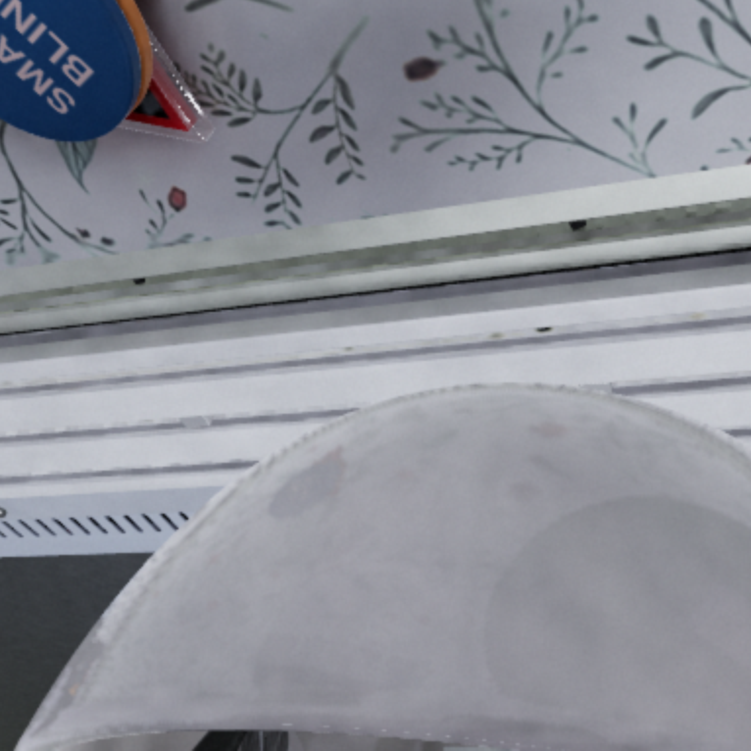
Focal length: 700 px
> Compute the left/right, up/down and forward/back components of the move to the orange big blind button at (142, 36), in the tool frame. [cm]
Left 8.1 cm, then up 7.8 cm, then forward 12.1 cm
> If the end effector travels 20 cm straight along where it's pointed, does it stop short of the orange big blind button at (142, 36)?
No
